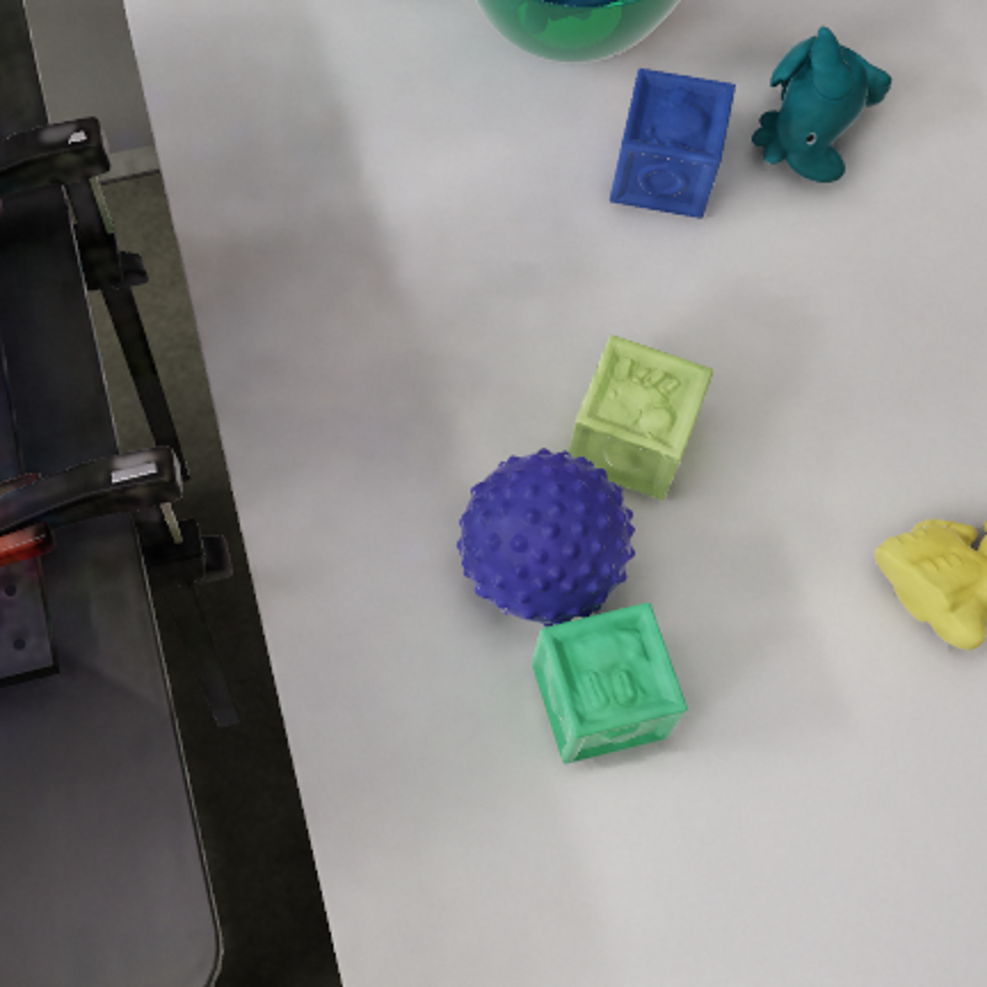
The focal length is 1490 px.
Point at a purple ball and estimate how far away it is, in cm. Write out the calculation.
Position in the image: (540, 503)
Opposite edges: (466, 509), (628, 563)
Size in the image = √((628 − 466)² + (563 − 509)²) = 171 px
Physical size ≈ 8.0 cm
Distance = focal length × physical size / size in the image = 1490 × 8.0 / 171 = 69.7 cm
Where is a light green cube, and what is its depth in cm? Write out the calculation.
Position in the image: (622, 398)
Opposite edges: (585, 396), (689, 436)
Size in the image = √((689 − 585)² + (436 − 396)²) = 111 px
Physical size ≈ 5.4 cm
Distance = focal length × physical size / size in the image = 1490 × 5.4 / 111 = 72.5 cm
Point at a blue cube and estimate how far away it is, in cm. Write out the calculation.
Position in the image: (663, 138)
Opposite edges: (659, 210), (686, 75)
Size in the image = √((686 − 659)² + (210 − 75)²) = 138 px
Physical size ≈ 7.4 cm
Distance = focal length × physical size / size in the image = 1490 × 7.4 / 138 = 79.9 cm
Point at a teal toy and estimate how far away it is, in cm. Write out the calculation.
Position in the image: (839, 81)
Opposite edges: (786, 163), (848, 48)
Size in the image = √((848 − 786)² + (163 − 48)²) = 131 px
Physical size ≈ 7.0 cm
Distance = focal length × physical size / size in the image = 1490 × 7.0 / 131 = 79.6 cm
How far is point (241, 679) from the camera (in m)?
1.407
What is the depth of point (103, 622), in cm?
65.2
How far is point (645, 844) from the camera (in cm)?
70.3
